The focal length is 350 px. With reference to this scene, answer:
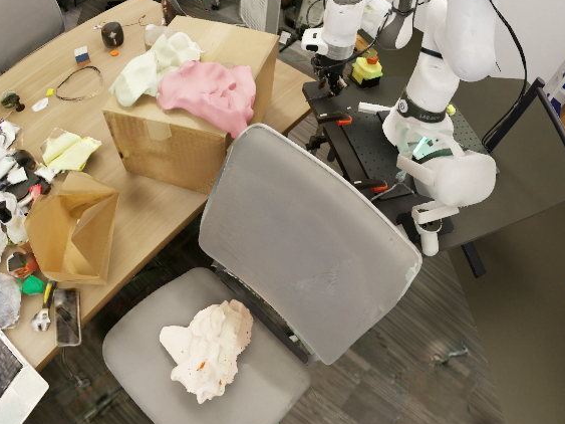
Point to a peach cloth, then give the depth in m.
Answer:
(198, 342), 0.836 m

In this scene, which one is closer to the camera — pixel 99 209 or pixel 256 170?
pixel 256 170

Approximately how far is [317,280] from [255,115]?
55.5 cm

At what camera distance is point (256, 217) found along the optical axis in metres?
0.690

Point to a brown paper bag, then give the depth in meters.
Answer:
[89, 247], 0.737 meters

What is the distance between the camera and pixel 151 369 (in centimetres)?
83.0

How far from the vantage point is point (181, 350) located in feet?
2.742

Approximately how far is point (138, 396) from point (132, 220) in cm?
49.0

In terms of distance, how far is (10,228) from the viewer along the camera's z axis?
661 millimetres

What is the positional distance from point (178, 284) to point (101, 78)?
84.7 centimetres

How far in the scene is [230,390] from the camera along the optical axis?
83.6 cm

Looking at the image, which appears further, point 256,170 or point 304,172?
point 256,170

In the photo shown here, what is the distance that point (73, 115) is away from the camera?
1.040 metres

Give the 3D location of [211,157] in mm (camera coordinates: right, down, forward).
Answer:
(-168, -130, 801)

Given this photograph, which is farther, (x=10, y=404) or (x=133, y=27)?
(x=133, y=27)

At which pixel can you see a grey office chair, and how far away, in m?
[346, 273], 0.620 m

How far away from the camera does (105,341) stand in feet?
2.781

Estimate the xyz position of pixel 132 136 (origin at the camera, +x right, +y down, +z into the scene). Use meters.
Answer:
(-0.373, -0.190, 0.796)

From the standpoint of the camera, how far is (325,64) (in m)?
0.826

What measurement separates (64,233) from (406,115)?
0.942 metres
